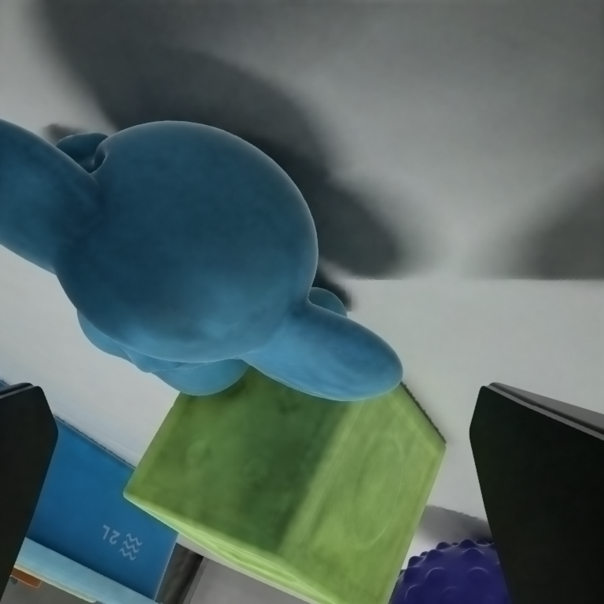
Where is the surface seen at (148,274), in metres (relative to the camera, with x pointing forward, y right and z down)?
(0.091, -0.020, -0.004)

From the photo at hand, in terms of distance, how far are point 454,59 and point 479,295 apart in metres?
0.053

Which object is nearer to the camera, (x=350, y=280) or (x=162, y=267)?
(x=162, y=267)

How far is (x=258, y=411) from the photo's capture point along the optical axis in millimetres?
170

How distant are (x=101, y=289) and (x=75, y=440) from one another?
46.9cm

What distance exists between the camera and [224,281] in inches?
3.63

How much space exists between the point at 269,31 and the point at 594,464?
68mm

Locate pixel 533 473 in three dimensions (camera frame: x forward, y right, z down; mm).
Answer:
(77, 26, 19)

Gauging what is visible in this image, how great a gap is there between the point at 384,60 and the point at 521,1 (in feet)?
0.065

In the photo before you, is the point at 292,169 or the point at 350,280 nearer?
the point at 292,169

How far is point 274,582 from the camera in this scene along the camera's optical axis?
19.5 centimetres

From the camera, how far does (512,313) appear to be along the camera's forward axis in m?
0.127

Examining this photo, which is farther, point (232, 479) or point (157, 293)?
point (232, 479)

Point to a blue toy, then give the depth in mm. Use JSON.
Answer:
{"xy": [235, 249], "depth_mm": 92}

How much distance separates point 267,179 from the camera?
9.8 centimetres

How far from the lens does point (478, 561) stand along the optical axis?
252mm

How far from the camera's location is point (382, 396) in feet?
0.557

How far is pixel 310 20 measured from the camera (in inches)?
3.52
